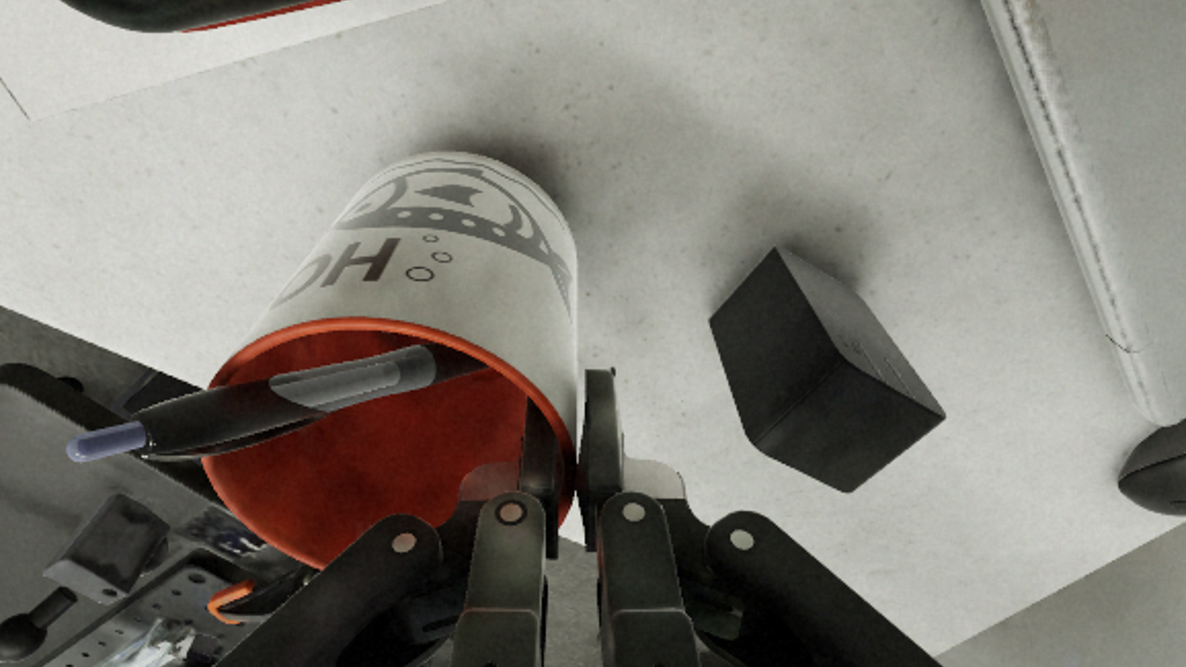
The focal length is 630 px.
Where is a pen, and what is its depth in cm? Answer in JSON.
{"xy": [308, 393], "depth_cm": 13.4}
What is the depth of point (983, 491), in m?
0.317
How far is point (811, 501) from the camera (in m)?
0.322
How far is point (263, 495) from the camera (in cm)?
15.3
